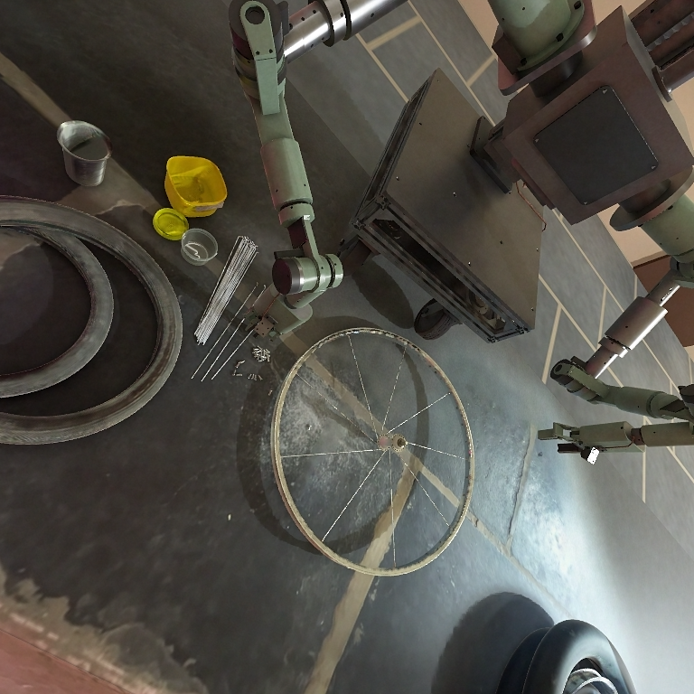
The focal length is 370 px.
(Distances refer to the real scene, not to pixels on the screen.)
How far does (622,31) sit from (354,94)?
1001 mm

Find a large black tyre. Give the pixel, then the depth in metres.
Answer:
(117, 242), 0.715 metres

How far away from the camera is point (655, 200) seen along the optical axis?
2.542 feet

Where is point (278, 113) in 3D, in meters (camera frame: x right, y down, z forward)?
(-0.107, -0.368, 0.577)

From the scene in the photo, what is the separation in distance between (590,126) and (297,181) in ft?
1.838

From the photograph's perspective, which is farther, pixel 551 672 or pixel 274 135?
pixel 551 672

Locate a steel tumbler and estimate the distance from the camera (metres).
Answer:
[84,164], 0.709 metres

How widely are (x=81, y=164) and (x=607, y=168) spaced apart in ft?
3.380

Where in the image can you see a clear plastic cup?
[201, 248]

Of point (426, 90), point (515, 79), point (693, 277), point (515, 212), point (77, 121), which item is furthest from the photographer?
point (515, 212)

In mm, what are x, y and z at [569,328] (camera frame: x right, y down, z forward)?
(1176, -98, 1934)

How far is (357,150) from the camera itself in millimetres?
1318

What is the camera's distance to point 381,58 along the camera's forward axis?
157.2 cm

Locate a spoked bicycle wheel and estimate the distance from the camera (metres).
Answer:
(383, 445), 0.979 metres

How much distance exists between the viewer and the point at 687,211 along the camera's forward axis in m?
0.773

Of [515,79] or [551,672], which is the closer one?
[515,79]

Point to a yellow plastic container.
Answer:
(206, 194)

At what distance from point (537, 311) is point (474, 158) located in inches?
40.37

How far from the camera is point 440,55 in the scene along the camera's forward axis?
6.243 feet

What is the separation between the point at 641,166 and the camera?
706mm

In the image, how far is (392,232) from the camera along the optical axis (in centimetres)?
90.8

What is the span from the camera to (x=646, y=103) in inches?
24.77
